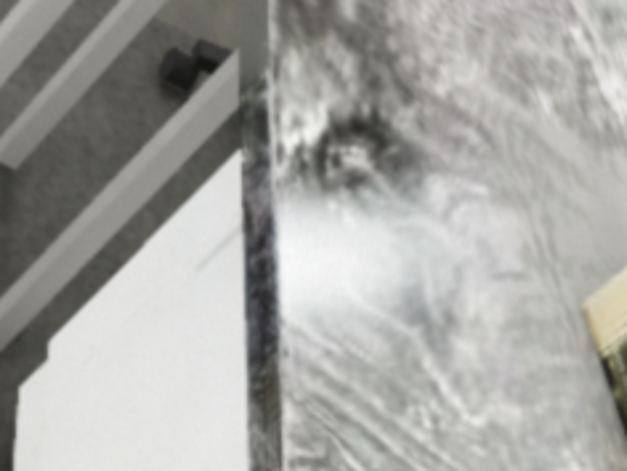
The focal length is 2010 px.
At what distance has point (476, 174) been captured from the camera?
1.539 m

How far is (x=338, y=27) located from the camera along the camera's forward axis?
1.538 metres

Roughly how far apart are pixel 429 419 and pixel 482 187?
0.874ft

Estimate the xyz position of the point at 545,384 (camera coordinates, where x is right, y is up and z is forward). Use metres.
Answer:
(0.165, -0.106, 1.433)

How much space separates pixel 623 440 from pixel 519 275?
143mm

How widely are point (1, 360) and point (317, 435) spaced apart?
4.338 feet

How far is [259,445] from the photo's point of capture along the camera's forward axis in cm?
124.7

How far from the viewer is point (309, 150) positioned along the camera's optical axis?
141.8 cm

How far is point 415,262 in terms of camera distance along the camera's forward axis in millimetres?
1420

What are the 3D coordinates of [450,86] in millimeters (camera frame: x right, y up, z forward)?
(108, 118, 1591)

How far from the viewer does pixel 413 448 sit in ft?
4.252

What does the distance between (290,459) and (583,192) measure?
0.499 m

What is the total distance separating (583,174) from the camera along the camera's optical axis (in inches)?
64.66

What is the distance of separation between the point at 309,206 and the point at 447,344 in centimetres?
13.4

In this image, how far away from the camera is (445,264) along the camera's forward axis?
1.441 metres

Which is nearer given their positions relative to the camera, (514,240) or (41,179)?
(514,240)

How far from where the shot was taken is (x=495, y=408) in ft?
4.520

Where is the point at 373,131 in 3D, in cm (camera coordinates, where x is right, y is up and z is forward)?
(4.4, 7.6, 148.3)

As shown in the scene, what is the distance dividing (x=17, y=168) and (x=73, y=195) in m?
0.089
